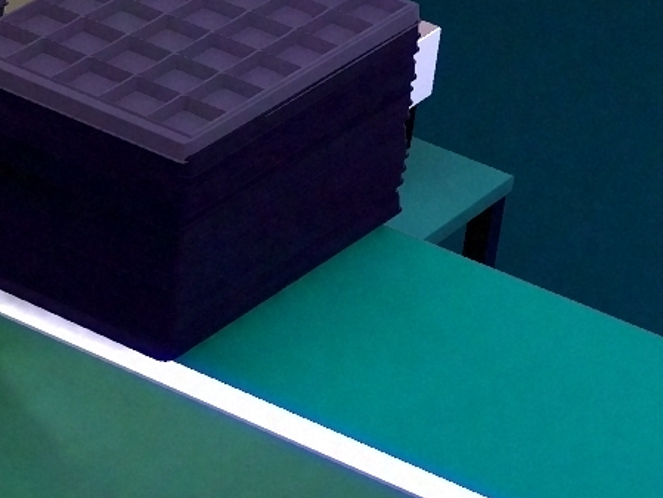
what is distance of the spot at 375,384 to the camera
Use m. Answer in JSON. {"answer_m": 3.99}
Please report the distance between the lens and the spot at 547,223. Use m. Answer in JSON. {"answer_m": 5.90}
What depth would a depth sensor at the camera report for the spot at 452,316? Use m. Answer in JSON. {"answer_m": 4.12}
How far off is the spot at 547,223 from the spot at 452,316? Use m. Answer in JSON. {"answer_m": 1.79}
